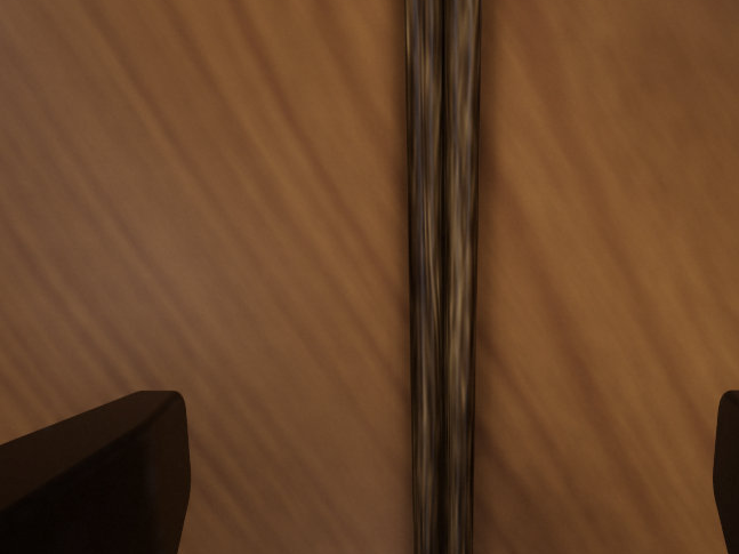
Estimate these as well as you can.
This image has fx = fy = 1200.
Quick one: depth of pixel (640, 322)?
about 15.8 centimeters

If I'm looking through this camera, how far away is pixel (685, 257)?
about 15.7 centimeters

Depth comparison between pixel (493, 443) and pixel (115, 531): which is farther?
pixel (493, 443)

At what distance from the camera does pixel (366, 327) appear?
about 16.1 centimeters

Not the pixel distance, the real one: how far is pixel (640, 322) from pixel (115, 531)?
about 8.8 centimeters

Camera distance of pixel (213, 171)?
about 16.0 centimeters

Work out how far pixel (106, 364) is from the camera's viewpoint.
about 16.4 centimeters

